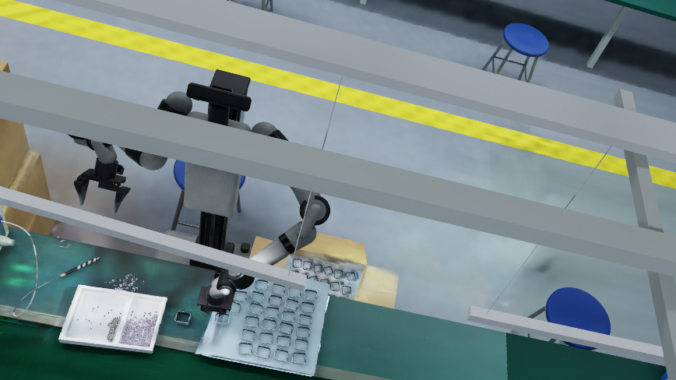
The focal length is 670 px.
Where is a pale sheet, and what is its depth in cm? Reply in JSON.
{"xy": [226, 344], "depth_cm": 210.6}
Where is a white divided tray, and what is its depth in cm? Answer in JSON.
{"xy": [94, 298], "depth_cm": 211.7}
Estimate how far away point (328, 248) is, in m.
2.919
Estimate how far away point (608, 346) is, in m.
1.979
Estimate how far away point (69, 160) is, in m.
3.217
